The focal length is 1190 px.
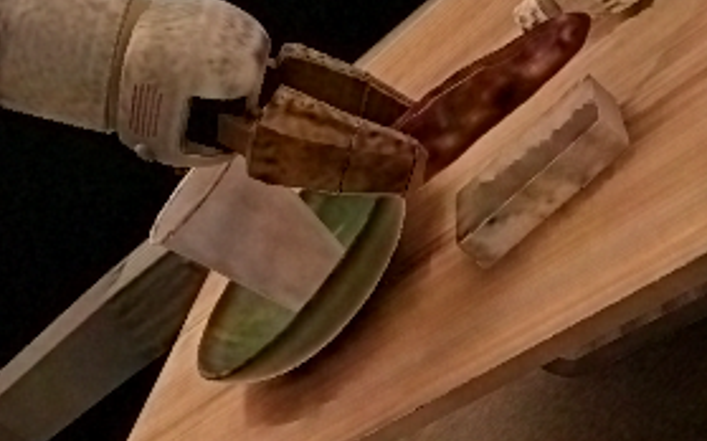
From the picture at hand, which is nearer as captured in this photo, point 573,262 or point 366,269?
point 573,262

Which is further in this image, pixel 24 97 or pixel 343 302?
pixel 343 302

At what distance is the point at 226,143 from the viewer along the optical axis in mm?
640

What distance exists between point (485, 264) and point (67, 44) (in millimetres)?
258

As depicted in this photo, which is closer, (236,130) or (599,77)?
(236,130)

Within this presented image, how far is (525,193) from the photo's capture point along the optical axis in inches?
25.75

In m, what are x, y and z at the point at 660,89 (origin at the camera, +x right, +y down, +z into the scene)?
(0.164, -0.070, 0.655)

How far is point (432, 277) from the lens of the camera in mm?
738

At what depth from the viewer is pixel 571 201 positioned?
25.69 inches

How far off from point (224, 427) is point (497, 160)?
30.4 cm

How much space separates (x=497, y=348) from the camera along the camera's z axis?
0.609 meters

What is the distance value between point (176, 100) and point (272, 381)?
0.291 m

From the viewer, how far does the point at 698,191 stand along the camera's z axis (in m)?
0.555

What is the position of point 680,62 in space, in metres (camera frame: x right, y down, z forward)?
(0.175, -0.085, 0.658)

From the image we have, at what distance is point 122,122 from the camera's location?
635 millimetres

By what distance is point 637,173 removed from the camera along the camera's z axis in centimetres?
61.3

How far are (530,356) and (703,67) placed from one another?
179 millimetres
